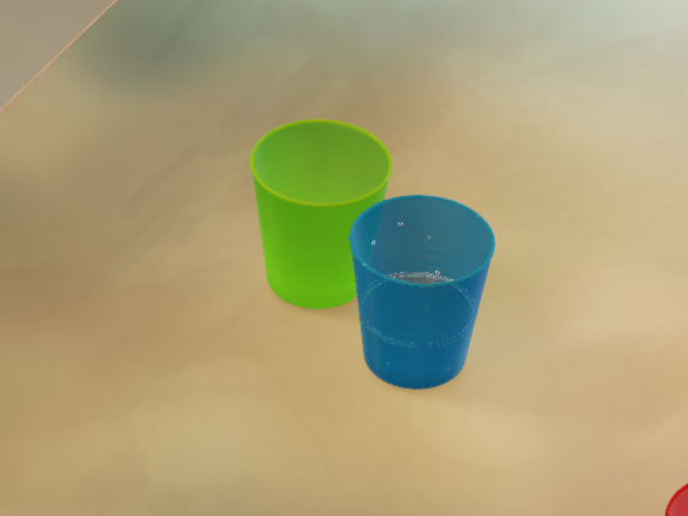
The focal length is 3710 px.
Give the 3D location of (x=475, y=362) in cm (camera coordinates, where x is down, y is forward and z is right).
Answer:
(5.5, 196.1, 7.0)

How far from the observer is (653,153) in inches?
83.13

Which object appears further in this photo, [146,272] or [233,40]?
[233,40]

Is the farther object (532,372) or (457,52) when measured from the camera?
(457,52)

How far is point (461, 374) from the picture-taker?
6.407 feet

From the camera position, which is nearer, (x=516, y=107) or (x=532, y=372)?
(x=532, y=372)

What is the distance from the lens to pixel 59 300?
1.99 meters

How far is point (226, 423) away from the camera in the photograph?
6.282 feet

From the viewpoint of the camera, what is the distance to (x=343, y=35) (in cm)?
219.0

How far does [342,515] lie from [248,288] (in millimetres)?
186

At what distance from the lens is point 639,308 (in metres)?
2.00

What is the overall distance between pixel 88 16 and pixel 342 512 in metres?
1.66

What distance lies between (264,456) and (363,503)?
0.200 ft

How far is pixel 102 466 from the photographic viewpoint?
74.24 inches

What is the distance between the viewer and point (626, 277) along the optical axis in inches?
79.62

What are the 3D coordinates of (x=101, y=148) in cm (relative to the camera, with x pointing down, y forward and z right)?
(-6.2, 209.5, -13.7)

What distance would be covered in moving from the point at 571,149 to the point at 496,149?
0.04m
